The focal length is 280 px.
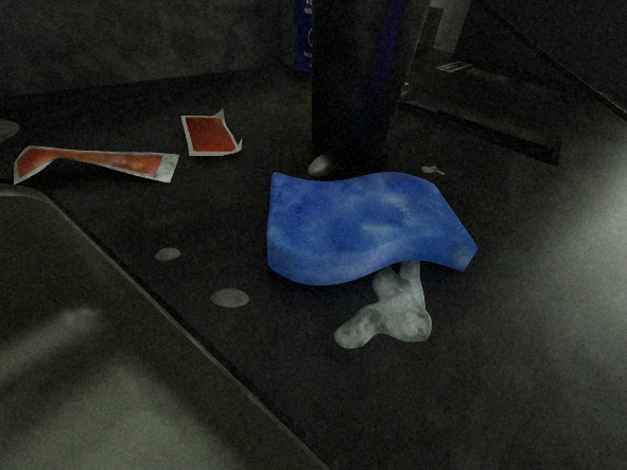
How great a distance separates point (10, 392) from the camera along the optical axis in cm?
23.6

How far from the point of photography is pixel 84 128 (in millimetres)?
242

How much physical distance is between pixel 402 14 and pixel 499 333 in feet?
0.625

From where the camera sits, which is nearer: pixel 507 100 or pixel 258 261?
pixel 258 261

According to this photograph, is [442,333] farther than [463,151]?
No

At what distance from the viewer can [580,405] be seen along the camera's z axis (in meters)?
0.101

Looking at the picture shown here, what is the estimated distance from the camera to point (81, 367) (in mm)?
249

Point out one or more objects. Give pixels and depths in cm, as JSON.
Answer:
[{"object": "blue sponge", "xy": [394, 222], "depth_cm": 14.9}, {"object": "sauce sachet", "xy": [201, 131], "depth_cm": 24.4}]

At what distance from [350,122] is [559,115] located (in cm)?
47.2

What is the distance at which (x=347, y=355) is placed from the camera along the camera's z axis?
0.378 feet

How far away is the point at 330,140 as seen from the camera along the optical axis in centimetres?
22.8

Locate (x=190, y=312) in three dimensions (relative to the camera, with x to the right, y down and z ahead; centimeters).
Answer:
(-5.1, 3.3, 12.8)

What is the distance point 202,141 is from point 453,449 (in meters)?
0.244

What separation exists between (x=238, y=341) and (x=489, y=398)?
0.104 m

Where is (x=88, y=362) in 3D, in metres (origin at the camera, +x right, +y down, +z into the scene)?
(-0.178, 0.103, 0.252)

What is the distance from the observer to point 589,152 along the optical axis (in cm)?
31.2

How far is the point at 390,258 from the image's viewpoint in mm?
147

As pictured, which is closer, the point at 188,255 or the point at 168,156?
the point at 188,255
